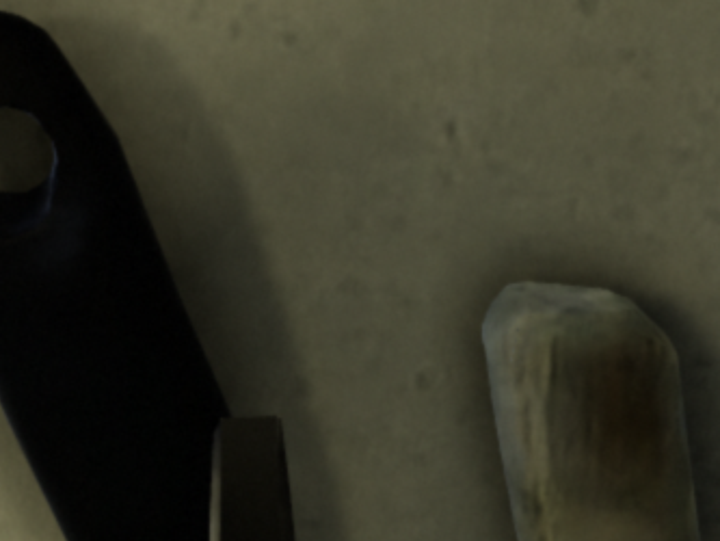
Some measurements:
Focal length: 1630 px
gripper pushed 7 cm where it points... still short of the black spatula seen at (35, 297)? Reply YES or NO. NO.
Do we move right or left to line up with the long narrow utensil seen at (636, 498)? I'm going with right.
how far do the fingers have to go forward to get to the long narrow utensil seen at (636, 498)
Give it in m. 0.053 m along the approach axis.
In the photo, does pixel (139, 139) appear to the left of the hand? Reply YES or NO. YES.
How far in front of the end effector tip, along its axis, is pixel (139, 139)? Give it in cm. Looks like 6.4 cm.
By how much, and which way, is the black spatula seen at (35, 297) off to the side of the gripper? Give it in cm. That's 5.3 cm to the left.
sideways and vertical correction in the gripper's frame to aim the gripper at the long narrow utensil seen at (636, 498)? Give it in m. The gripper should go 0.028 m to the right and 0.027 m down.
